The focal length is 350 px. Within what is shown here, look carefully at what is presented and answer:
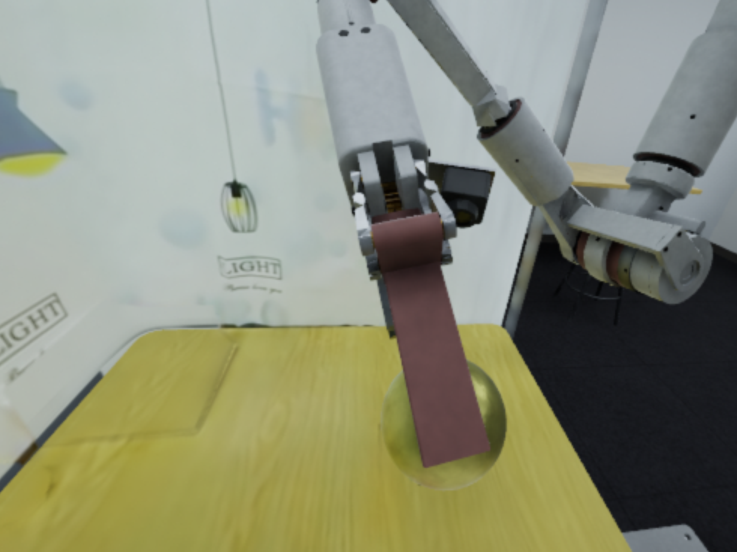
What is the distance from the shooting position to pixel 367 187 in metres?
0.14

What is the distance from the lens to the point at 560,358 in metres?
1.59

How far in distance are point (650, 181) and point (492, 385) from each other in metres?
0.31

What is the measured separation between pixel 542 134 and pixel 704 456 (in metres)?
1.62

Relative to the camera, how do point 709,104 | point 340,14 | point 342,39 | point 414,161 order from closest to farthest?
point 414,161, point 342,39, point 340,14, point 709,104

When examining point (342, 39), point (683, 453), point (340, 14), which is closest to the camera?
point (342, 39)

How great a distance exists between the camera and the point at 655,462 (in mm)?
1102

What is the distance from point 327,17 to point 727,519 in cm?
167.8

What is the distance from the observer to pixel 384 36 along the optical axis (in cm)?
17.3

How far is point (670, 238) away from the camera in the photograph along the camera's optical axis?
0.24 meters

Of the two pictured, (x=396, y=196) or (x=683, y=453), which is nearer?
(x=396, y=196)

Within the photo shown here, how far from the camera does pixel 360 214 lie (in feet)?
0.39

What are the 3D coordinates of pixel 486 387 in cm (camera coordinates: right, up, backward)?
(4.5, -4.0, -11.9)

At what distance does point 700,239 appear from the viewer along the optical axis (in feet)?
0.83

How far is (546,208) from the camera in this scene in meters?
0.34

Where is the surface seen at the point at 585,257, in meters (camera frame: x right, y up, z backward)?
(0.239, 0.020, -0.334)

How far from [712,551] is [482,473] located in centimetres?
145.3

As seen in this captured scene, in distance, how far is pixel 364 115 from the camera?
5.99 inches

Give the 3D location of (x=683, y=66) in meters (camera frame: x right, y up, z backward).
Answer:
(0.304, 0.200, -0.278)

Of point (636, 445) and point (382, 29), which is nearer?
point (382, 29)

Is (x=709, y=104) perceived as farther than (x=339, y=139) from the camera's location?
Yes

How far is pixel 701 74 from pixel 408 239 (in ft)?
1.21

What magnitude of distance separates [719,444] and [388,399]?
1.84 meters
